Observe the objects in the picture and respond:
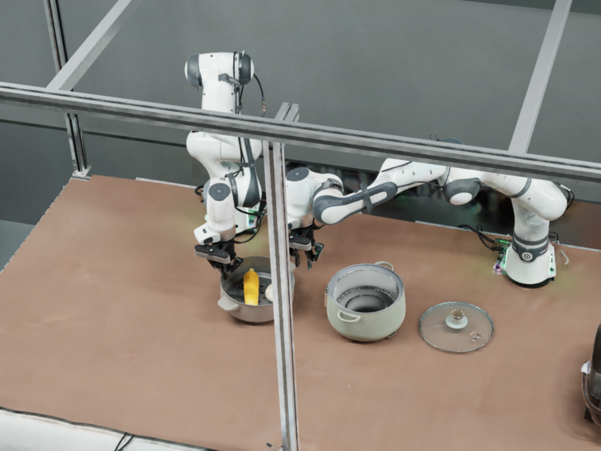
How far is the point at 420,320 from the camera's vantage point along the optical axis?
4.330m

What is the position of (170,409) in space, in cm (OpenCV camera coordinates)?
(-39.4, 55.9, 407.4)

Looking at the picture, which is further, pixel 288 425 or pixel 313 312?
pixel 313 312

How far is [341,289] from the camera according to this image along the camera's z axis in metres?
4.369

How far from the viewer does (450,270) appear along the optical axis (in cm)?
453.6

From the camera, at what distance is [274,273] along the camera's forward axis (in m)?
3.453

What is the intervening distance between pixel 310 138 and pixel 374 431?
1.170 meters

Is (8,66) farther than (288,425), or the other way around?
(8,66)

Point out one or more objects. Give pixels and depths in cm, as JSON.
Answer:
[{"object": "green pot", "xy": [358, 304], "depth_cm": 434.1}, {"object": "clear glass pot lid", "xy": [450, 322], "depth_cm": 428.0}, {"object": "yellow corn", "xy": [251, 275], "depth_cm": 444.1}]

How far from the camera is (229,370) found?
13.768 ft

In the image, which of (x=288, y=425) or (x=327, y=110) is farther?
(x=327, y=110)

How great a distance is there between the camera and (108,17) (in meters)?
3.620

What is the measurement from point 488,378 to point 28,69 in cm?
246.9

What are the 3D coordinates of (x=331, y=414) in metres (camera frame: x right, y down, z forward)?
(0.092, 0.567, 4.032)

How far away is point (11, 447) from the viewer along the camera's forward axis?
3.995 m

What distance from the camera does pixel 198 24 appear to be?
5.156 meters

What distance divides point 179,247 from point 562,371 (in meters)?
1.399

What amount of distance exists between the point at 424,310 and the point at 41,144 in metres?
2.125
